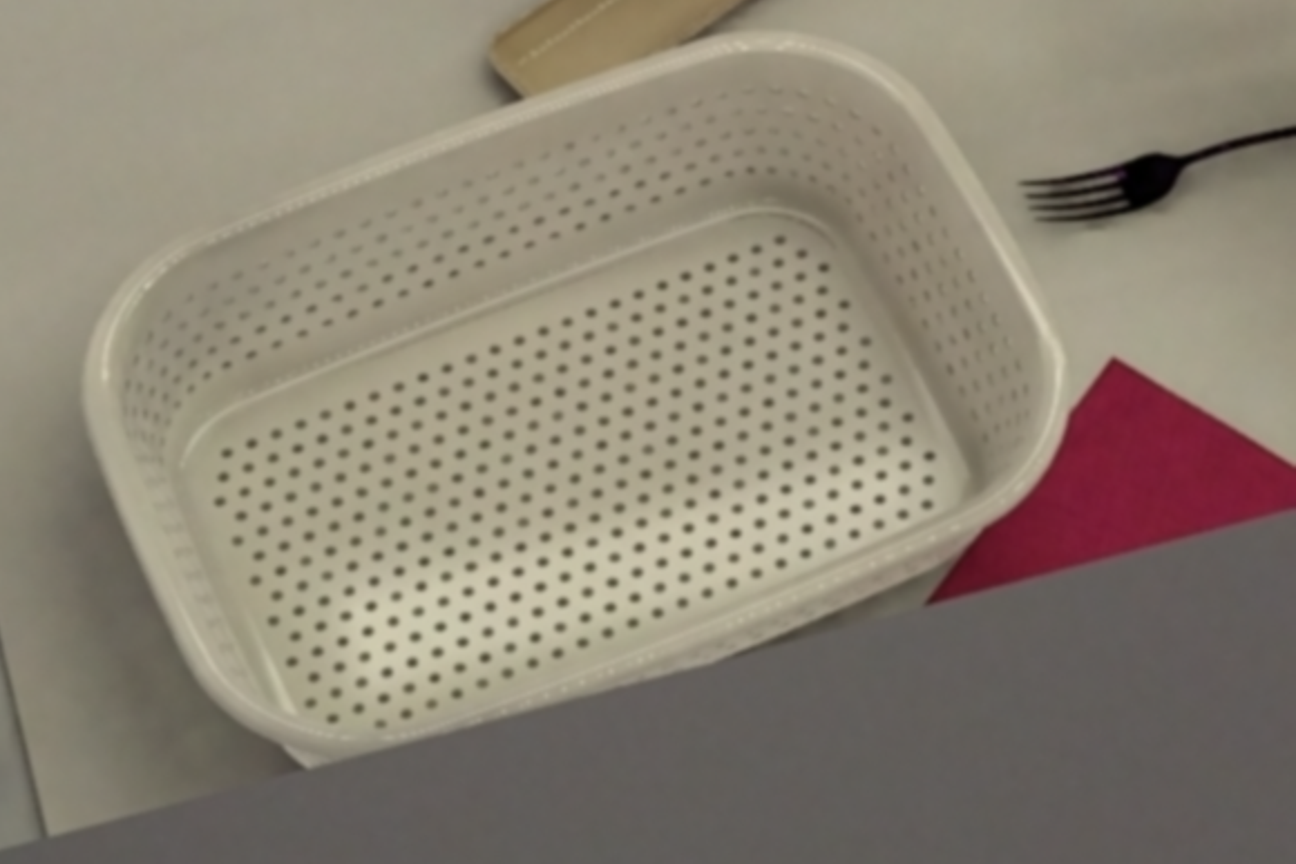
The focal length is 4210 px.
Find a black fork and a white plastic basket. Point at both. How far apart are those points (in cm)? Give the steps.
Black fork: pixel (1131, 175), depth ≈ 172.8 cm
White plastic basket: pixel (208, 632), depth ≈ 153.9 cm
Offset across the image ≈ 40.3 cm
Depth offset = 172.8 − 153.9 = 18.9 cm
Distance = √(offset across the image² + depth offset²) = √(40.3² + 18.9²) = 44.5 cm
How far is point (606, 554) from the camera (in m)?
1.637
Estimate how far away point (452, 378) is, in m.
1.682
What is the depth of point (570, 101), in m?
1.652
